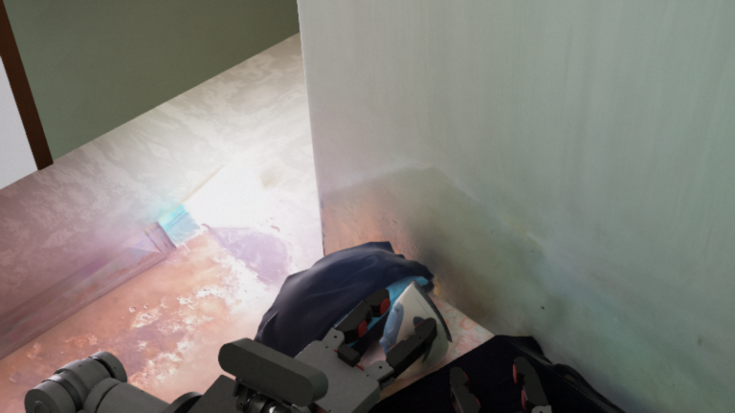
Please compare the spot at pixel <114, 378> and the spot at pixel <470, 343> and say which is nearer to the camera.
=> The spot at pixel <114, 378>
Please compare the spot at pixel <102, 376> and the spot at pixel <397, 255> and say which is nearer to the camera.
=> The spot at pixel <102, 376>
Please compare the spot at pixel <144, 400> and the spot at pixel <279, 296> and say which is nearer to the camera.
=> The spot at pixel <144, 400>
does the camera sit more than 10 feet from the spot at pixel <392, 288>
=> No
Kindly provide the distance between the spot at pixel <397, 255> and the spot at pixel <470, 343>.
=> About 1.0 feet
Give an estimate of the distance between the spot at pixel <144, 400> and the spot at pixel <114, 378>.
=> About 0.4 feet
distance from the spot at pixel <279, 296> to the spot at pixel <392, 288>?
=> About 0.9 feet
